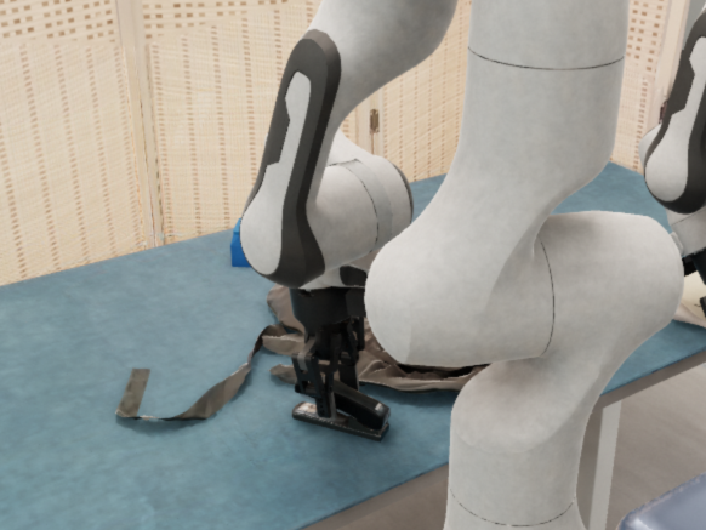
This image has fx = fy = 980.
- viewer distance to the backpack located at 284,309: 1.36 metres
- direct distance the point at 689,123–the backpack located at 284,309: 0.59 metres
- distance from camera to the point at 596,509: 1.93 metres
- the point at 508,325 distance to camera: 0.72 metres
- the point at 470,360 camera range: 0.73 metres
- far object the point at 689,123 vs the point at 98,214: the point at 98,214
